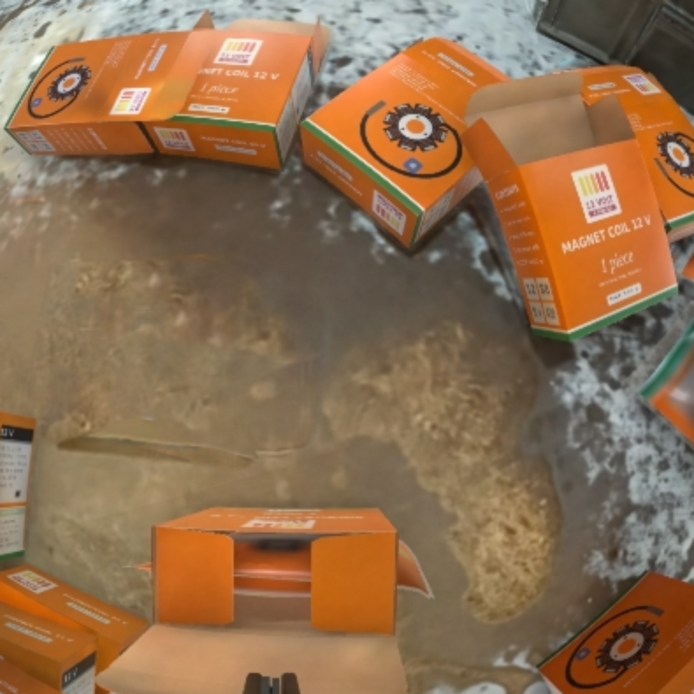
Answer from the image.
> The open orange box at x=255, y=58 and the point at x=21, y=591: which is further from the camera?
the open orange box at x=255, y=58
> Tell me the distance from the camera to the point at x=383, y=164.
29.3 centimetres
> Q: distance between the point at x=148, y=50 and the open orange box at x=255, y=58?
9.6 centimetres
